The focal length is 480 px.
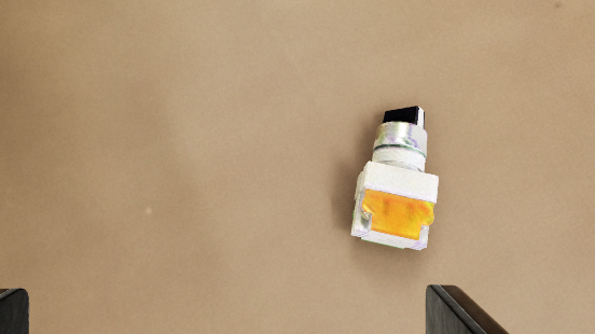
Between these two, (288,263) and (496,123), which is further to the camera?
(496,123)

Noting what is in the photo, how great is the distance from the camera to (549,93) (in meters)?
0.295

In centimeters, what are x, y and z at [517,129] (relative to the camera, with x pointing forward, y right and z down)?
(28.8, 13.2, -2.3)

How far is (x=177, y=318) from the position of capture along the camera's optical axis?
9.85 inches

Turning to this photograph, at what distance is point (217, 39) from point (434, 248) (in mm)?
178

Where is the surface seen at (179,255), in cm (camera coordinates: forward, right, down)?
(25.8, -6.3, 4.7)

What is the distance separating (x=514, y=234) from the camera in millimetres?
271

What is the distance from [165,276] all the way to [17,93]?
0.464 feet

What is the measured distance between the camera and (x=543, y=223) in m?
0.274

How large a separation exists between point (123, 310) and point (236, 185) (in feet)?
0.281

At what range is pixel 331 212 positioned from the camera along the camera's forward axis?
0.269 m

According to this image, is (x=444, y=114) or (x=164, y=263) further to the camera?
(x=444, y=114)

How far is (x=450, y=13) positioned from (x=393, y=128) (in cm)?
10.7

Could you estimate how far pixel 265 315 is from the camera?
0.253 meters

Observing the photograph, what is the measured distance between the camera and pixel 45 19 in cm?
29.0

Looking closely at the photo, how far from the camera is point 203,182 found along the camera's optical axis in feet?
0.883

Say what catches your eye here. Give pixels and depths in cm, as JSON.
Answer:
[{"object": "switch", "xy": [397, 167], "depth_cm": 24.6}]
